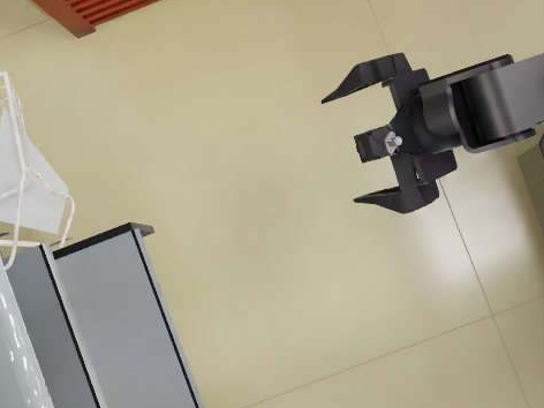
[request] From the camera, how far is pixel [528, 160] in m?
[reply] 1.70 metres.
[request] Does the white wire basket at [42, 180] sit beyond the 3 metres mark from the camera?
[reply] Nope.
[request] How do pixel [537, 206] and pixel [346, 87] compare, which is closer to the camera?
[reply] Pixel [346, 87].
